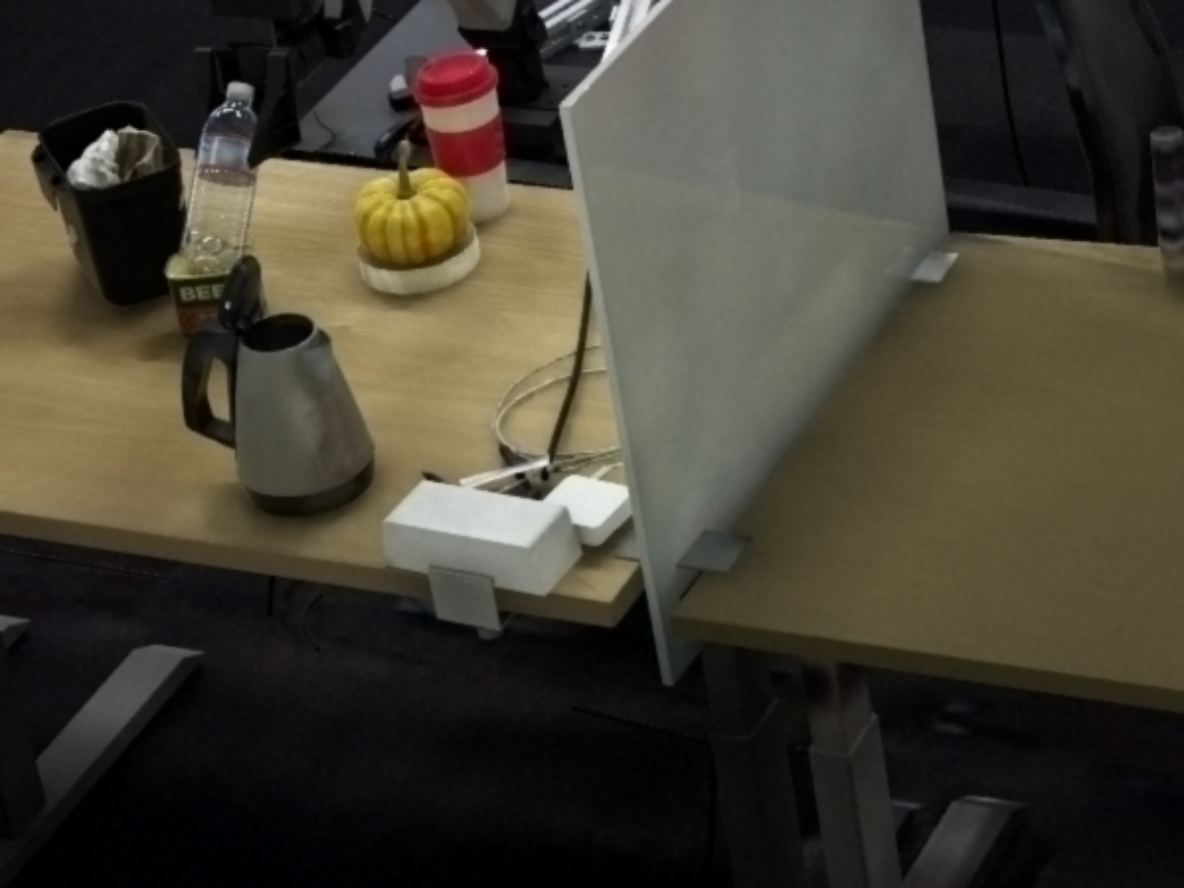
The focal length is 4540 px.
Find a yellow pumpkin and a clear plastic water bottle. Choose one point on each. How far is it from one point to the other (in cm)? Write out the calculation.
Yellow pumpkin: at (437, 202), depth ≈ 497.7 cm
Clear plastic water bottle: at (216, 163), depth ≈ 463.2 cm
Offset in the image plane ≈ 20.2 cm
Depth offset = 497.7 − 463.2 = 34.5 cm
Straight-line distance = √(offset in the image plane² + depth offset²) = √(20.2² + 34.5²) = 40.0 cm
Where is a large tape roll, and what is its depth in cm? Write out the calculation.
Pixel: (400, 281)
Edge pixels: (361, 273), (477, 251)
Span in pixels = √((477 − 361)² + (273 − 251)²) = 118 px
Physical span ≈ 13.0 cm
Distance from the camera = focal length × physical span / span in pixels = 4540 × 13.0 / 118 = 500.2 cm
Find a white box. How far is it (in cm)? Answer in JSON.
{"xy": [457, 529], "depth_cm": 447.9}
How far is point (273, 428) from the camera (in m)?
4.592
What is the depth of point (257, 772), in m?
5.585
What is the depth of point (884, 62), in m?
4.744
